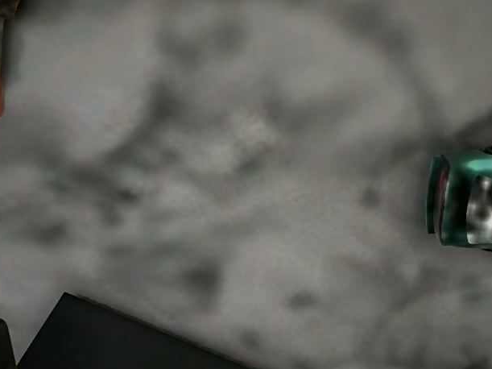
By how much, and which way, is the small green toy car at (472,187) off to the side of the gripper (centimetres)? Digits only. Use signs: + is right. 4.5
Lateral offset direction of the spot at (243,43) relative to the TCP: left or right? left
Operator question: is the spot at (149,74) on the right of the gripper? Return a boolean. False
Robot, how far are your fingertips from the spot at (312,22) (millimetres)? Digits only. 79
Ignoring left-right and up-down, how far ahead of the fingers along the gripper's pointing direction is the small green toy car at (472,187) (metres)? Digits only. 0.052
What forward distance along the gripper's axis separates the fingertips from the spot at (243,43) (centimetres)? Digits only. 6.2
